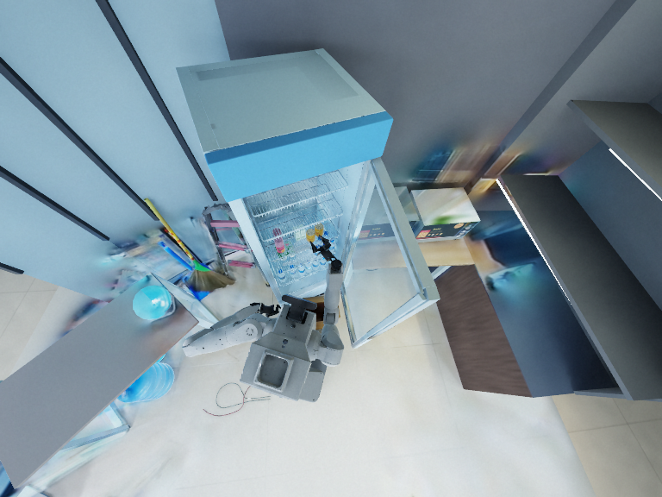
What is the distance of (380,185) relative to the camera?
0.85m

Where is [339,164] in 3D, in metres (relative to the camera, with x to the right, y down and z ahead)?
(0.030, -0.312, 0.828)

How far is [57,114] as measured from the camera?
104.8cm

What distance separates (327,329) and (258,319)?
416 mm

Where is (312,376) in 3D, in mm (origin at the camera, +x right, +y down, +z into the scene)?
(-141, 972, 1691)

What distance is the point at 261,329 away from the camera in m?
1.16

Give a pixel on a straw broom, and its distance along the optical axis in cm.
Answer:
[199,281], 231.9 cm

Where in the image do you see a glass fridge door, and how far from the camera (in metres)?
(370,281), 1.266 metres

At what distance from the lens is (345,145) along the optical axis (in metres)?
0.77

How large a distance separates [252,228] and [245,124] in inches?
16.50

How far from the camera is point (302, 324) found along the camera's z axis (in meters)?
1.11

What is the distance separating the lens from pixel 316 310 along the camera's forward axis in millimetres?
2222

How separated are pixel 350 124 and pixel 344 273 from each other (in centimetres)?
130.8

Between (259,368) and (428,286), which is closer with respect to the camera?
(428,286)

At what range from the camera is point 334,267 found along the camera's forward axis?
1.37 m

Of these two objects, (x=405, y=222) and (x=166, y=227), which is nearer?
(x=405, y=222)

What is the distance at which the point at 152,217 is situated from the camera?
171.0cm

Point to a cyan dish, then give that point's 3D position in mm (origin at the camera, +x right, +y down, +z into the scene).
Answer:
(146,305), at (-1233, 382, 1486)

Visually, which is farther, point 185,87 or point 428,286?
point 185,87

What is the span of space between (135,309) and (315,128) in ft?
5.45
